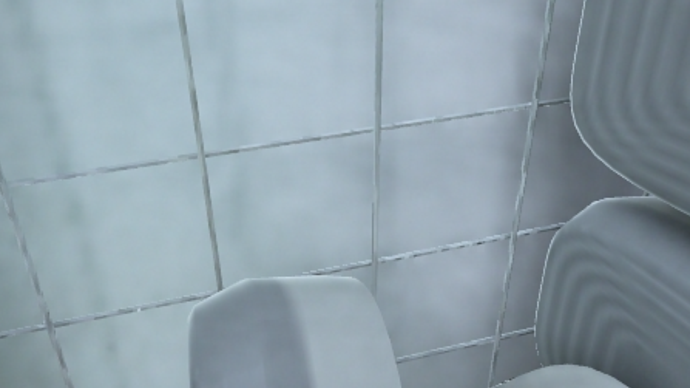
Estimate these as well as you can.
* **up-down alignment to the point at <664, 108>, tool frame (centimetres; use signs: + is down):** -5.8
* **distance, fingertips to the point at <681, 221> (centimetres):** 11.9
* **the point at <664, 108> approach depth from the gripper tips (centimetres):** 3.1
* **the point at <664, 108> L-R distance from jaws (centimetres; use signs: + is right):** 9.4
